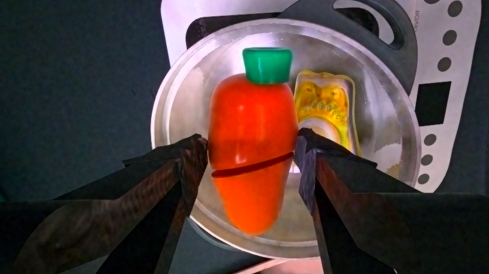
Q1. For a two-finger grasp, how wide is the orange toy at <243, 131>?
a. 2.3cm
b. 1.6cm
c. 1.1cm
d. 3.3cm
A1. d.

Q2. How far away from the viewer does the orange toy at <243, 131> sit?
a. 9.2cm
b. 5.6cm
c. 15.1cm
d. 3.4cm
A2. a.

